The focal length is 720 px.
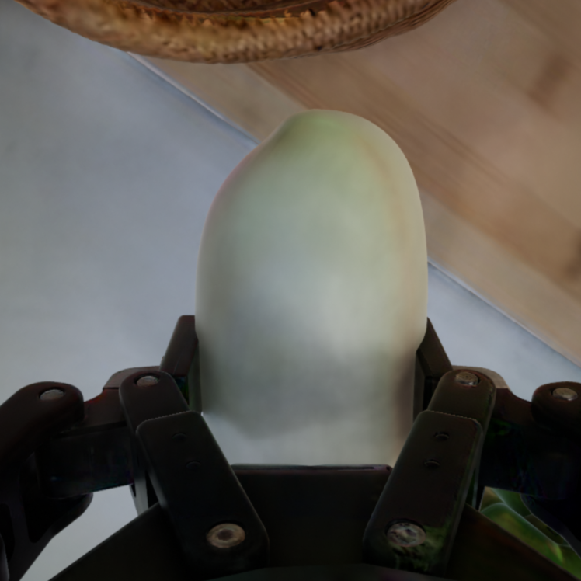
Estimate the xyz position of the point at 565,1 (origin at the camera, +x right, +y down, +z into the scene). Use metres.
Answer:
(0.103, -0.108, 0.268)

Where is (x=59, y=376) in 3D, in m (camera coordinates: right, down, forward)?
(-0.103, 0.038, 0.321)

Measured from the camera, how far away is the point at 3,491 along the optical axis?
0.13 metres

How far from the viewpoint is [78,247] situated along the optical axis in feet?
1.01

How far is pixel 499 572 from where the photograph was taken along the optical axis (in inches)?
4.05

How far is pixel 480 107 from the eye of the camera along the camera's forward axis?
27.6cm

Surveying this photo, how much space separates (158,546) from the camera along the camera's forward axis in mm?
108

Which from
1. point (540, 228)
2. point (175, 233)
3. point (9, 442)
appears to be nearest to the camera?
point (9, 442)

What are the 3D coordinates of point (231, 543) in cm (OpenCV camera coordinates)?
(-0.8, 3.5, 10.0)

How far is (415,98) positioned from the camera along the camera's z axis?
0.28 metres

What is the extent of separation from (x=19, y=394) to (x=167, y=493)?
0.05m

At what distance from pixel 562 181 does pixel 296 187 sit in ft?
0.55

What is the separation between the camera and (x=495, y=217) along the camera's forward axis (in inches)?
11.22

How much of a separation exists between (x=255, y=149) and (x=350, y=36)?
5.9 centimetres

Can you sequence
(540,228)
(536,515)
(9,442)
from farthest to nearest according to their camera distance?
(540,228), (536,515), (9,442)

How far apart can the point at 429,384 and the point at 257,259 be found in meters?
0.05

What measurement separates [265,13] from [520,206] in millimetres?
134

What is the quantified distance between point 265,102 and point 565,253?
134mm

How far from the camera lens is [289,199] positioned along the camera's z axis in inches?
6.05

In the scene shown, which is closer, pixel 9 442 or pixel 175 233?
pixel 9 442

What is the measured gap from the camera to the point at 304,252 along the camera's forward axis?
151mm

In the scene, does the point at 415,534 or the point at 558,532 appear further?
the point at 558,532

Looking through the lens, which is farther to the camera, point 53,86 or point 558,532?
point 53,86
